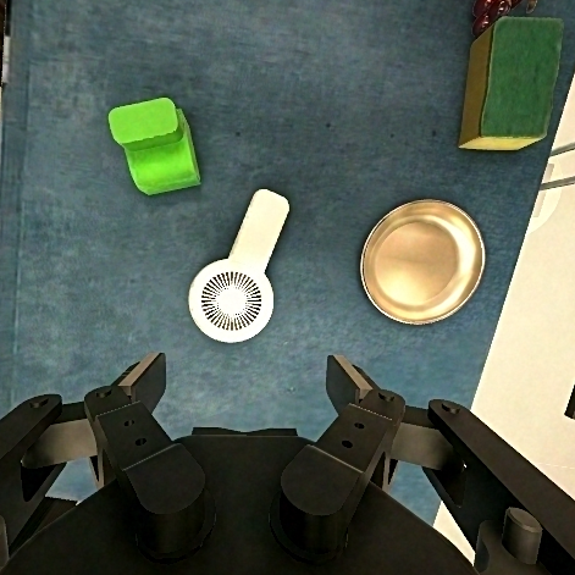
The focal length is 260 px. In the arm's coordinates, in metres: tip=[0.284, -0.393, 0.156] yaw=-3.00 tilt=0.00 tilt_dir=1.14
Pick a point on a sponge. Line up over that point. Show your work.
Sponge: at (492, 103)
Spot straight below the gripper: (248, 310)
Error right in the image ≈ 0.236 m
Error up in the image ≈ 0.212 m
Image right, in the arm's axes = (cos(yaw), sin(yaw)) = (cos(-3.00), sin(-3.00)) = (-0.990, -0.141)
Image up, in the arm's axes = (-sin(yaw), cos(yaw)) = (0.141, -0.990)
Move = error right × image right + error up × image up = 0.236 × (-0.990, -0.141) + 0.212 × (0.141, -0.990) = (-0.204, -0.243) m
Goal = tip + move = (0.284, -0.393) + (-0.204, -0.243) = (0.080, -0.636) m
Length of the move = √((-0.204)² + (-0.243)²) = 0.317 m
Lined up already (within 0.02 m)? 0.317 ≥ 0.02, so no
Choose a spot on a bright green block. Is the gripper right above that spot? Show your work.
Bright green block: at (162, 154)
Spot straight below the gripper: (248, 310)
Error right in the image ≈ -0.086 m
Error up in the image ≈ 0.155 m
Image right, in the arm's axes = (cos(yaw), sin(yaw)) = (cos(-3.00), sin(-3.00)) = (-0.990, -0.141)
Image up, in the arm's axes = (-sin(yaw), cos(yaw)) = (0.141, -0.990)
Move = error right × image right + error up × image up = -0.086 × (-0.990, -0.141) + 0.155 × (0.141, -0.990) = (0.107, -0.141) m
Goal = tip + move = (0.284, -0.393) + (0.107, -0.141) = (0.391, -0.534) m
Length of the move = √(0.107² + (-0.141)²) = 0.177 m
Lined up (within 0.02 m)? 0.177 ≥ 0.02, so no
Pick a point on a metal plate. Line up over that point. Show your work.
Metal plate: at (419, 272)
Spot straight below the gripper: (248, 310)
Error right in the image ≈ 0.200 m
Error up in the image ≈ 0.041 m
Image right, in the arm's axes = (cos(yaw), sin(yaw)) = (cos(-3.00), sin(-3.00)) = (-0.990, -0.141)
Image up, in the arm's axes = (-sin(yaw), cos(yaw)) = (0.141, -0.990)
Move = error right × image right + error up × image up = 0.200 × (-0.990, -0.141) + 0.041 × (0.141, -0.990) = (-0.192, -0.069) m
Goal = tip + move = (0.284, -0.393) + (-0.192, -0.069) = (0.092, -0.462) m
Length of the move = √((-0.192)² + (-0.069)²) = 0.204 m
Lined up already (within 0.02 m)? 0.204 ≥ 0.02, so no
